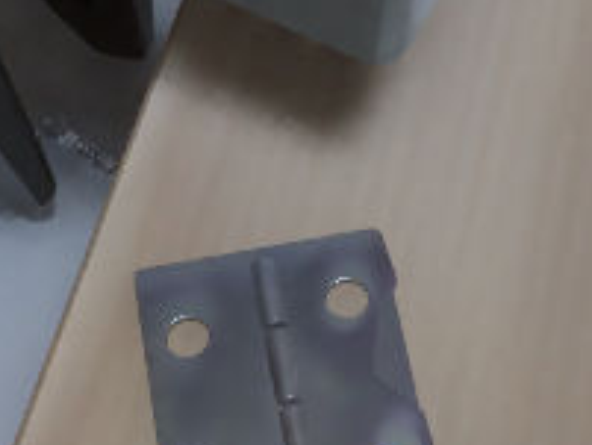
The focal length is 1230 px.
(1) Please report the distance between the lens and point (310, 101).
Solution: 17.2 cm
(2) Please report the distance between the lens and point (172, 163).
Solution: 16.8 cm
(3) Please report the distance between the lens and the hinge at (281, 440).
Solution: 14.7 cm
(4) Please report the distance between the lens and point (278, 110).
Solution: 17.1 cm
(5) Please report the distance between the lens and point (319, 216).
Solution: 16.3 cm
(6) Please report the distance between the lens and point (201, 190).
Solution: 16.6 cm
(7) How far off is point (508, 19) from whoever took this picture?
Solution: 17.7 cm
